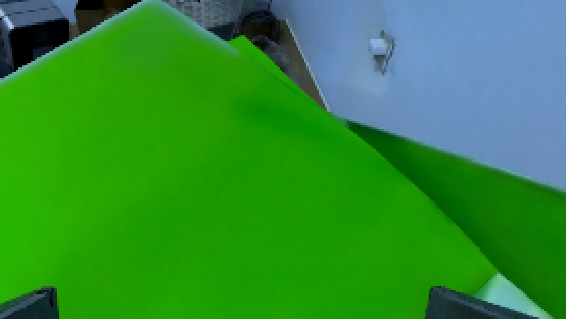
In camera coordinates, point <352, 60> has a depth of 127.5 cm.
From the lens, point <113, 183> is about 13.6 cm away.
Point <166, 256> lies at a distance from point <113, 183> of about 3.8 cm.
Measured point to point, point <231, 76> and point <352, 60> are 116.2 cm apart.
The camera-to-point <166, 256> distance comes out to 12.2 cm.
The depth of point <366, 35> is 117.3 cm.
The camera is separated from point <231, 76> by 17.3 cm.
